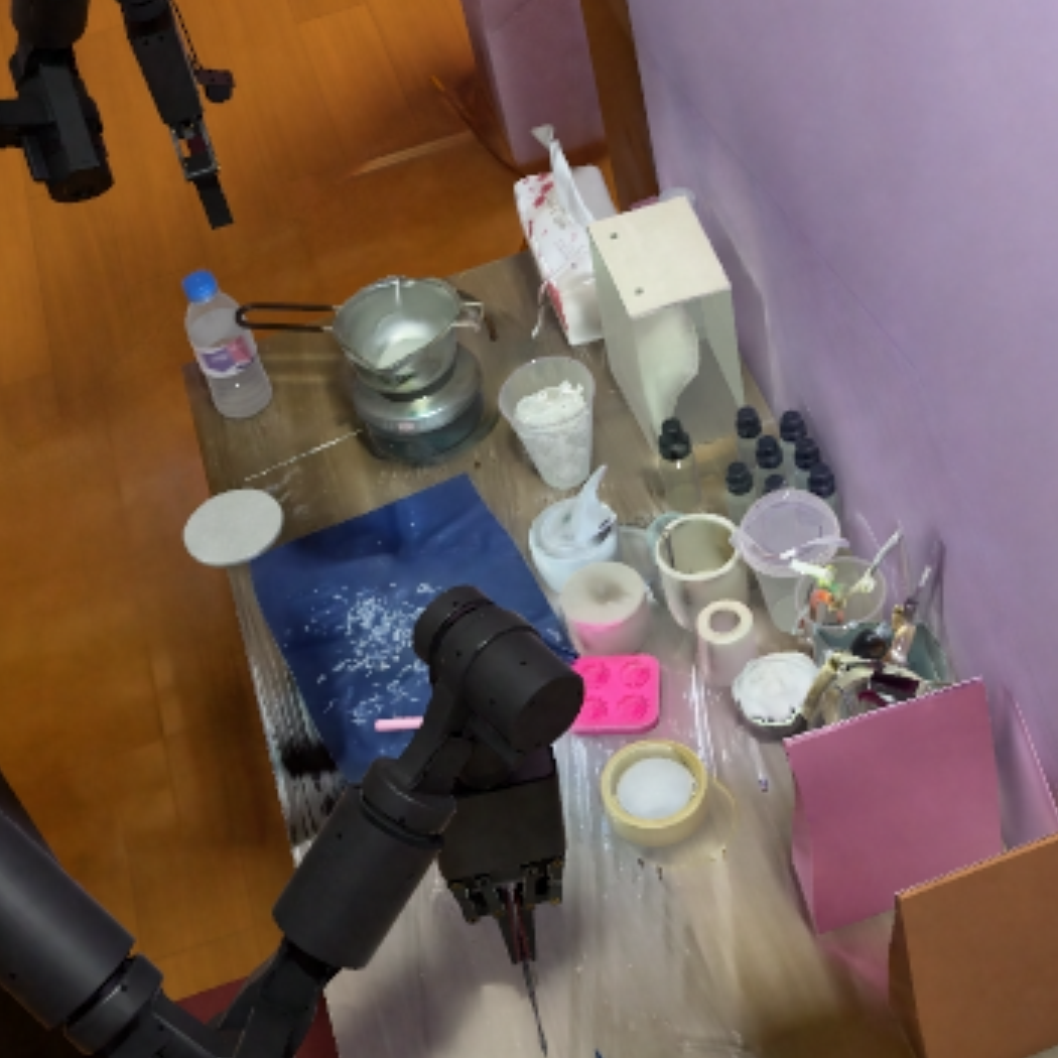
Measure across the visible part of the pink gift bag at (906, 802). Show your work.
Physical span ≈ 17.1 cm
Endpoints: (792, 839), (997, 773)
Apparent span = √((997 − 792)² + (839 − 773)²) = 215 px
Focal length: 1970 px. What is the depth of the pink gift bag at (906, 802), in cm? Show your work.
Distance from the camera = focal length × physical span / apparent span = 1970 × 17.1 / 215 = 156.7 cm
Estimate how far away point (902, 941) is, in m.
1.397
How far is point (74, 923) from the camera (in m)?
1.169
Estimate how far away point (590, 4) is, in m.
2.262
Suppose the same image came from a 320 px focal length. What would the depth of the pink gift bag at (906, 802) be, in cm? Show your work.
Distance from the camera = focal length × physical span / apparent span = 320 × 17.1 / 215 = 25.5 cm
